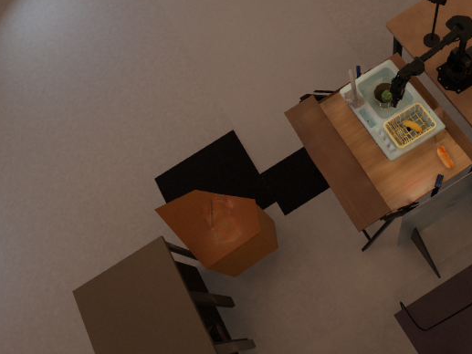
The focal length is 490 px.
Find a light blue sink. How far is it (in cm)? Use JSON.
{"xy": [374, 118], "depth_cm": 204.1}
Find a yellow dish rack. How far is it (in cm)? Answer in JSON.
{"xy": [398, 141], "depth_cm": 201.9}
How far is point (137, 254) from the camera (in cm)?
215.7
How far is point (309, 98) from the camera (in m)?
2.13
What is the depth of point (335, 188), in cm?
196.9
